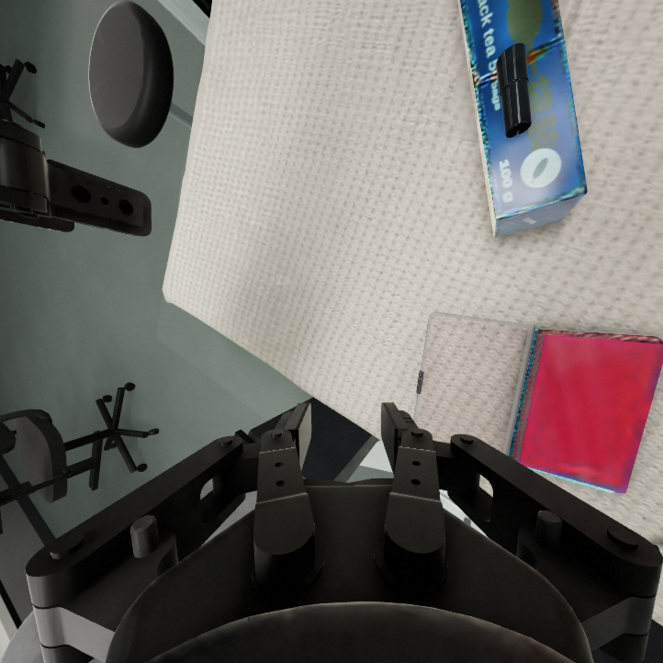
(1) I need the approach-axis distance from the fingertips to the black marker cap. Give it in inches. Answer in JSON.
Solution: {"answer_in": 1.5}
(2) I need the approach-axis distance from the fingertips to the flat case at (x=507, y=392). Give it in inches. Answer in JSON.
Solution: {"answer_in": 2.7}
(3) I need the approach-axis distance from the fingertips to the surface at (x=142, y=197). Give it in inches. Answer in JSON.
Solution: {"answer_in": 0.3}
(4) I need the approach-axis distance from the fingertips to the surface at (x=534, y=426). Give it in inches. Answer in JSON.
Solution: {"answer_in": 2.5}
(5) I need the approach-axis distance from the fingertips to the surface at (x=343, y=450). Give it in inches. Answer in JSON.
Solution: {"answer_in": 10.4}
